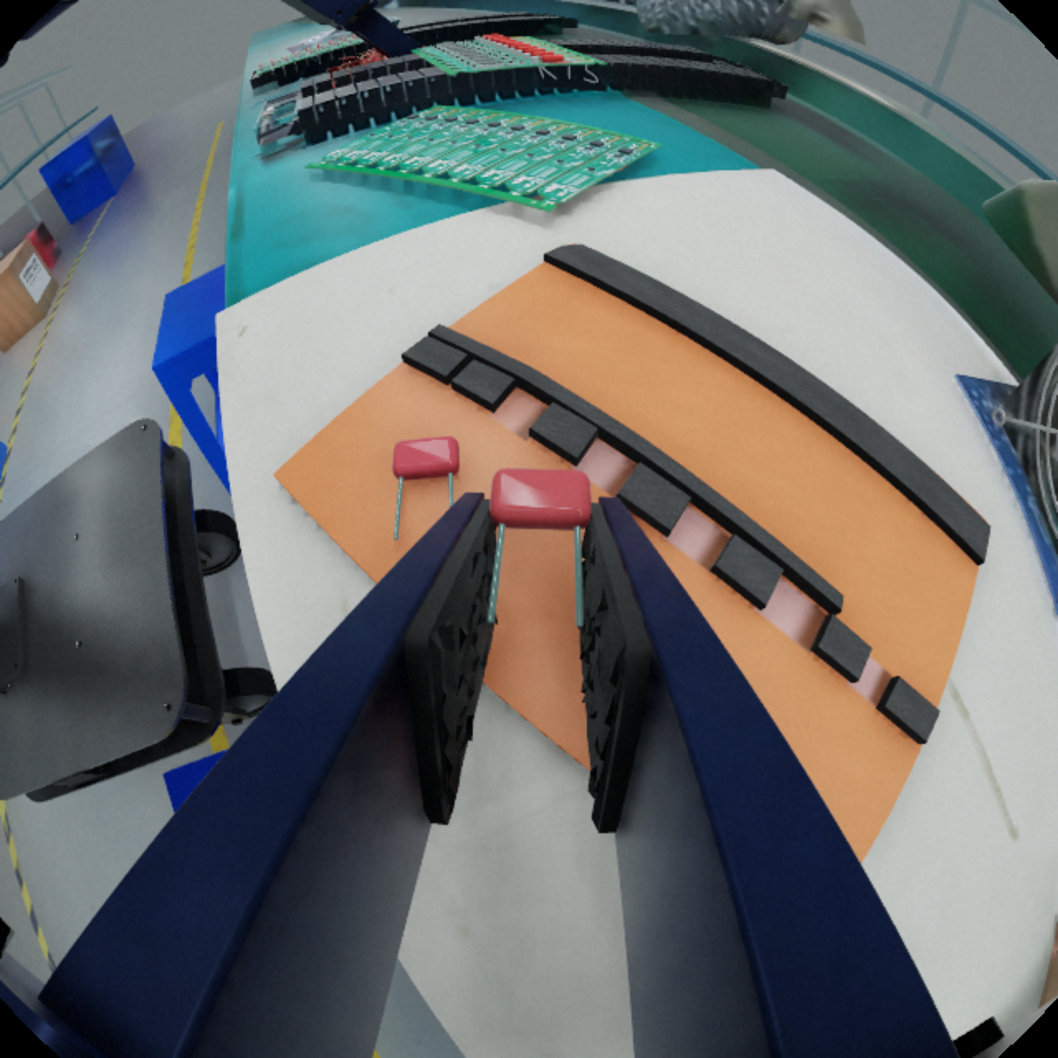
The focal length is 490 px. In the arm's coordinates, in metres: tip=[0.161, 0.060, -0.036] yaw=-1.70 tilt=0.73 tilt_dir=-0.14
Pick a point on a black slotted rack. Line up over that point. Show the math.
Black slotted rack: at (387, 80)
Spot straight below the gripper: (538, 590)
Gap right in the image ≈ -0.117 m
Gap up in the image ≈ 0.348 m
Image right, in the arm's axes = (cos(yaw), sin(yaw)) = (cos(-1.70), sin(-1.70)) = (-0.129, -0.992)
Image up, in the arm's axes = (-sin(yaw), cos(yaw)) = (0.992, -0.129)
Move = gap right × image right + gap up × image up = -0.117 × (-0.129, -0.992) + 0.348 × (0.992, -0.129) = (0.360, 0.071) m
Goal = tip + move = (0.161, 0.060) + (0.360, 0.071) = (0.521, 0.131) m
Length of the move = √(0.360² + 0.071²) = 0.367 m
Lined up before moving (within 0.02 m)? 0.367 ≥ 0.02, so no
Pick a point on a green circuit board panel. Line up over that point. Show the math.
Green circuit board panel: at (407, 141)
Spot straight below the gripper: (538, 590)
Gap right in the image ≈ -0.082 m
Gap up in the image ≈ 0.254 m
Image right, in the arm's axes = (cos(yaw), sin(yaw)) = (cos(-1.70), sin(-1.70)) = (-0.129, -0.992)
Image up, in the arm's axes = (-sin(yaw), cos(yaw)) = (0.992, -0.129)
Move = gap right × image right + gap up × image up = -0.082 × (-0.129, -0.992) + 0.254 × (0.992, -0.129) = (0.263, 0.049) m
Goal = tip + move = (0.161, 0.060) + (0.263, 0.049) = (0.424, 0.109) m
Length of the move = √(0.263² + 0.049²) = 0.268 m
Lined up before moving (within 0.02 m)? 0.268 ≥ 0.02, so no
